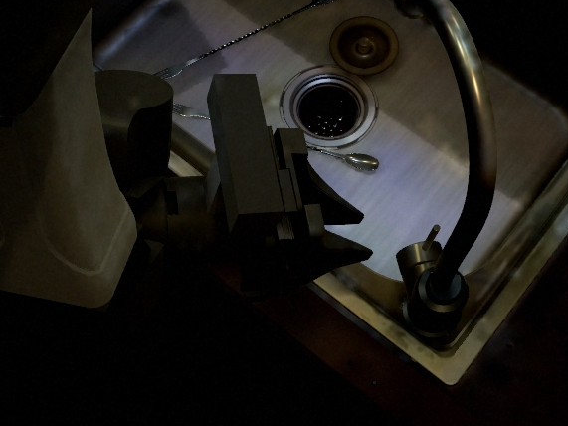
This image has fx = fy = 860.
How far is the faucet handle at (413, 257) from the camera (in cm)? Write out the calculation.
Physical size ≈ 3.8 cm
Endpoints: (398, 269), (437, 241)
Apparent size = √((437 - 398)² + (269 - 241)²) = 48 px
Depth = focal length × physical size / apparent size = 860 × 3.8 / 48 = 68.1 cm
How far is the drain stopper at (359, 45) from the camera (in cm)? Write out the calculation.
Physical size ≈ 8.1 cm
Endpoints: (329, 45), (398, 45)
Apparent size = 398 - 329 = 69 px
Depth = focal length × physical size / apparent size = 860 × 8.1 / 69 = 101.0 cm
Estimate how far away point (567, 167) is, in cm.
76.7
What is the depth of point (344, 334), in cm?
69.5
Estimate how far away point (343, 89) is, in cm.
101.1
